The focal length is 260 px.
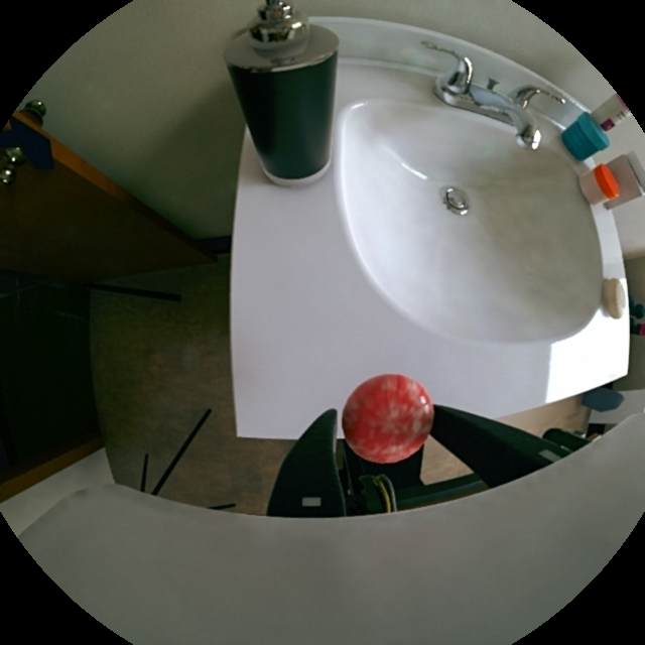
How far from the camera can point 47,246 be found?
491 millimetres

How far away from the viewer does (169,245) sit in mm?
774

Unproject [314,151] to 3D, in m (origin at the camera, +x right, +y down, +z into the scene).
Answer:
(-0.006, -0.128, 0.164)

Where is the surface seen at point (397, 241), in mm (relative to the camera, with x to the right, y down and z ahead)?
(91, -99, 294)

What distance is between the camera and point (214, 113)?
313 mm

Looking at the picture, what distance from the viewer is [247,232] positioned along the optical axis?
0.209 m

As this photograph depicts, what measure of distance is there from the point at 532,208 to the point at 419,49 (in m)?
0.305

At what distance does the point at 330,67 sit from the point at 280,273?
15.8 cm

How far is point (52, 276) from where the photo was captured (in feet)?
2.582

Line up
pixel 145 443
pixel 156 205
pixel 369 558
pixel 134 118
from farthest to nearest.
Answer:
1. pixel 145 443
2. pixel 156 205
3. pixel 134 118
4. pixel 369 558

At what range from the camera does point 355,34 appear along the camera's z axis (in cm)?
16.9

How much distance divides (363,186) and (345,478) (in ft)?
3.392

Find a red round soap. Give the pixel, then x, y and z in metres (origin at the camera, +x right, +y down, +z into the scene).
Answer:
[378, 430], at (0.028, 0.054, 0.119)

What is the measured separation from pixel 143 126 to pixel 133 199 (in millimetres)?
239

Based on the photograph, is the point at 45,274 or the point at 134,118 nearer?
the point at 134,118

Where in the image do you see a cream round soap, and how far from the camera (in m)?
[611, 307], 0.197 m

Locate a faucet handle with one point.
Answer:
[462, 70]

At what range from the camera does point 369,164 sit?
277 mm

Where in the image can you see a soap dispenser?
[289, 90]

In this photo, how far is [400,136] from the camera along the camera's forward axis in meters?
0.275

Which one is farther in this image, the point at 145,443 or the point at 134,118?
the point at 145,443
